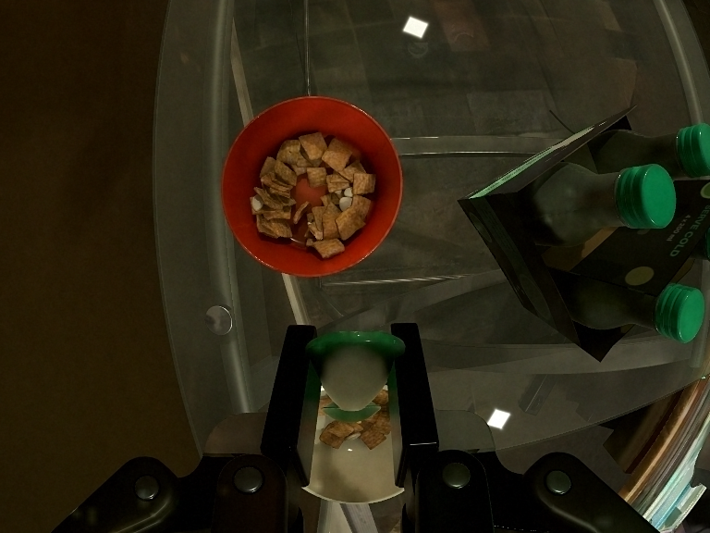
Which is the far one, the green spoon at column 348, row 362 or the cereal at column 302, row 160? cereal
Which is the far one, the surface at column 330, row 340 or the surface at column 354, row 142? surface at column 354, row 142
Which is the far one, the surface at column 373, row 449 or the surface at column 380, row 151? surface at column 373, row 449
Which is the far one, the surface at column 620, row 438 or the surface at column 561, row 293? surface at column 620, row 438
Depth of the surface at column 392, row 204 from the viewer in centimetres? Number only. 21.6
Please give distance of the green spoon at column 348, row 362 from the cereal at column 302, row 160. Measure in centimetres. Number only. 20.1
